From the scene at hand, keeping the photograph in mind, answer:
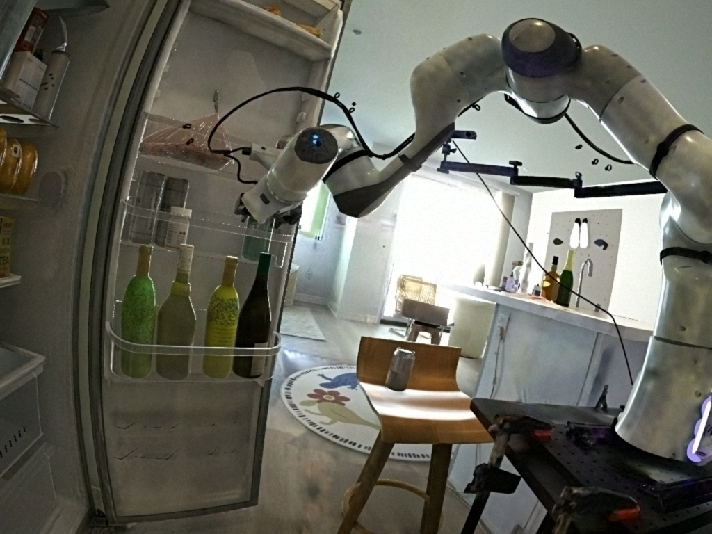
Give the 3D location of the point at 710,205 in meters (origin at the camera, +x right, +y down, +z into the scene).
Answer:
(0.395, -0.069, 0.258)

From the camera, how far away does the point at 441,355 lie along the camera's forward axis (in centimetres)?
113.4

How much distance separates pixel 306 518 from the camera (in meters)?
1.072

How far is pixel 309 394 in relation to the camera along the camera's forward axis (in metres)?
2.247

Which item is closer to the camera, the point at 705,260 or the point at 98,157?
the point at 705,260

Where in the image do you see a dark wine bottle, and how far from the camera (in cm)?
(248, 319), 74.9 cm

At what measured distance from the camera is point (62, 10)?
52.0cm

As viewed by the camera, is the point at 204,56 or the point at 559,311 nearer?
the point at 204,56

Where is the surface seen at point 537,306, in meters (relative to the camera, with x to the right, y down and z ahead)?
(0.658, 0.145, 1.187)

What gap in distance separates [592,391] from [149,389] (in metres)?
1.245

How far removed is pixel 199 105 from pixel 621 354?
1420mm

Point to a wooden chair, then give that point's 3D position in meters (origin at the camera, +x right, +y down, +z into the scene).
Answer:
(438, 402), at (0.235, 0.386, 0.962)

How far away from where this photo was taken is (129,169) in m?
0.600

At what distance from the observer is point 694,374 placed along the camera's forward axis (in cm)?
29.1

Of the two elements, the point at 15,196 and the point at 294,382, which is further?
the point at 294,382

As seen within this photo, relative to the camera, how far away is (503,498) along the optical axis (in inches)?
43.34

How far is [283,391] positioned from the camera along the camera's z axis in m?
2.210

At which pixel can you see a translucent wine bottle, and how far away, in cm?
(176, 322), 63.3 cm

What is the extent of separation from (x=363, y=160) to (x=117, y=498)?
1030 mm

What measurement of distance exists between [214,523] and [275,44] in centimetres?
146.8
